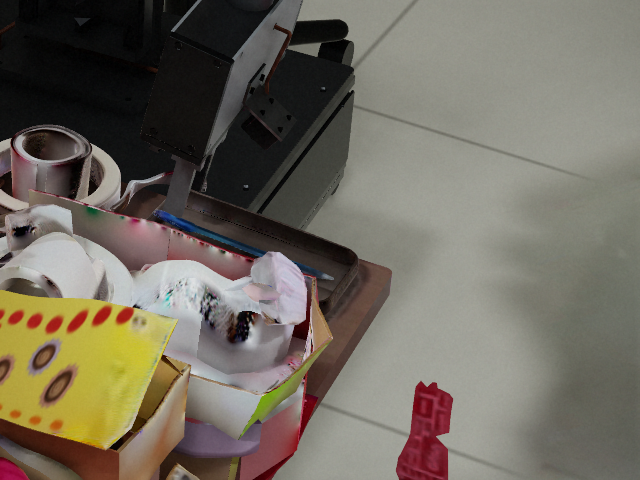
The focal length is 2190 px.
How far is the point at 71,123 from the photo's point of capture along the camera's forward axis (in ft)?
7.31

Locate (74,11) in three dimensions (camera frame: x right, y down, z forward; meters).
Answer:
(-0.252, -0.235, 2.256)

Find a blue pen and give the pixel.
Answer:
(236, 244)

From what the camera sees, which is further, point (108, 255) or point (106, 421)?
point (108, 255)

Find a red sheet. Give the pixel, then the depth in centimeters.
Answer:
(413, 461), 171.2 centimeters

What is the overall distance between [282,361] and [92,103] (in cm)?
94.7

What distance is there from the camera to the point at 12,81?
2278mm

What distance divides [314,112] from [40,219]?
945 millimetres

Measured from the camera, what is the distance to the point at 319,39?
3.00 metres

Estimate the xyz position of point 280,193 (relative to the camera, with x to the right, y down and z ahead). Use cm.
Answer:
(-4.0, -4.7, 221.2)

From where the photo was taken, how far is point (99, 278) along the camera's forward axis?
4.406ft

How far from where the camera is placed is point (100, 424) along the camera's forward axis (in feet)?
3.88

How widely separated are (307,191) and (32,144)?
0.79 metres

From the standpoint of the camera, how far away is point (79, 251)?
1335mm

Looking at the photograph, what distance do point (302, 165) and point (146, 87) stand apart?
180mm

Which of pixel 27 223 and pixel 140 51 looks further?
pixel 140 51

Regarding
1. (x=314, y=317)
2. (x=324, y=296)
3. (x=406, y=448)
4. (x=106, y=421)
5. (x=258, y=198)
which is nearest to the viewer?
(x=106, y=421)

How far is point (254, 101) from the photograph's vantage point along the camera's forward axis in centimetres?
143.3

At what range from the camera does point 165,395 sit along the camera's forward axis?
1.22 m
